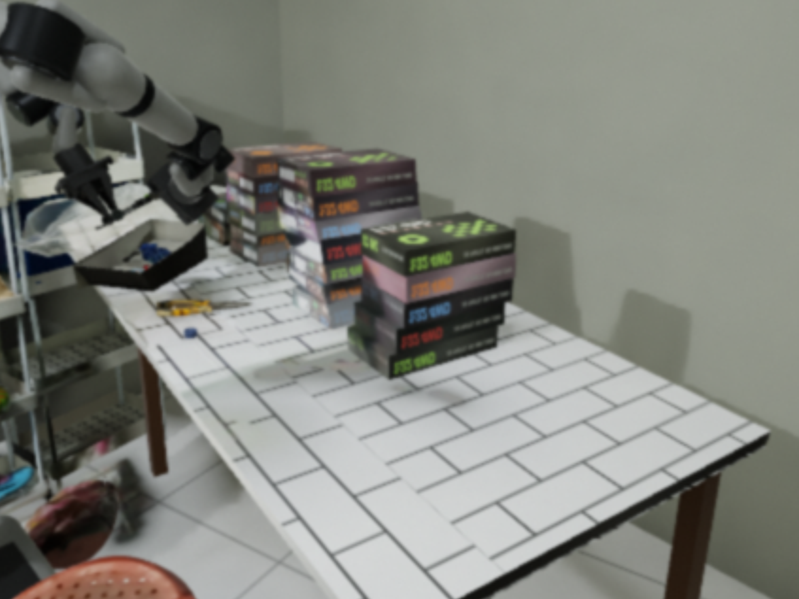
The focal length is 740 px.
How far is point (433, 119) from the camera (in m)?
2.022
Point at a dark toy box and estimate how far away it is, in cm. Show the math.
Pixel: (427, 250)
Edge pixels: (364, 256), (515, 231)
Apparent size = √((515 − 364)² + (256 − 231)²) = 153 px
True size ≈ 23.9 cm
Depth = focal length × true size ÷ apparent size = 740 × 23.9 ÷ 153 = 115.6 cm
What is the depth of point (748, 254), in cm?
148.9
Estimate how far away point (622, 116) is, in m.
1.622
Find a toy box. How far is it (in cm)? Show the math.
Pixel: (316, 180)
Edge pixels: (277, 179), (415, 165)
Apparent size = √((415 − 277)² + (179 − 165)²) = 139 px
True size ≈ 24.5 cm
Depth = focal length × true size ÷ apparent size = 740 × 24.5 ÷ 139 = 130.4 cm
